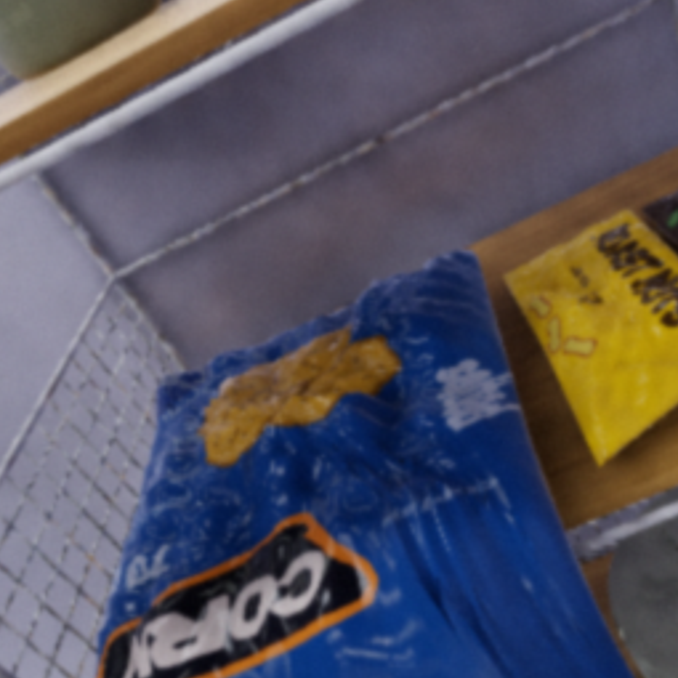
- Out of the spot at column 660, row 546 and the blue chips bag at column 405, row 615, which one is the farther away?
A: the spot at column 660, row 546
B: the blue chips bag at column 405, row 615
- A
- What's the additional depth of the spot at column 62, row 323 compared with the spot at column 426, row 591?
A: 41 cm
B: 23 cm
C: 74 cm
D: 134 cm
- B
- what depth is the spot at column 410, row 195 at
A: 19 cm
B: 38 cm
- B
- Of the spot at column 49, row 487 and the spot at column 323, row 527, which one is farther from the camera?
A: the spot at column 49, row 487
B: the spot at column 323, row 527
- A
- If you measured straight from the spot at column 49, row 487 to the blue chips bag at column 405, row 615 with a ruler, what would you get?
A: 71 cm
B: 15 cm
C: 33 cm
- C
